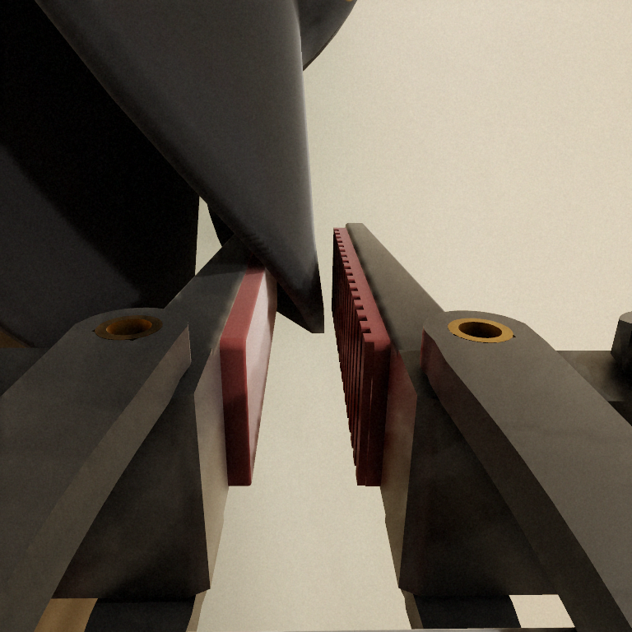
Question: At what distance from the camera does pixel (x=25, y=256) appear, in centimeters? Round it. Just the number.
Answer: 8

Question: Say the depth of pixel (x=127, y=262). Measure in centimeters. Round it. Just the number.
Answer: 10

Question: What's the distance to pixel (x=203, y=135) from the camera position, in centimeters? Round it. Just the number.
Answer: 7

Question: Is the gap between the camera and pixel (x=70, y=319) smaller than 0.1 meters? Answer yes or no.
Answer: Yes

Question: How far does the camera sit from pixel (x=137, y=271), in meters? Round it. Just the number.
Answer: 0.10

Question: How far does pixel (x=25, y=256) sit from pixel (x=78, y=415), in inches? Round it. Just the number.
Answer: 2

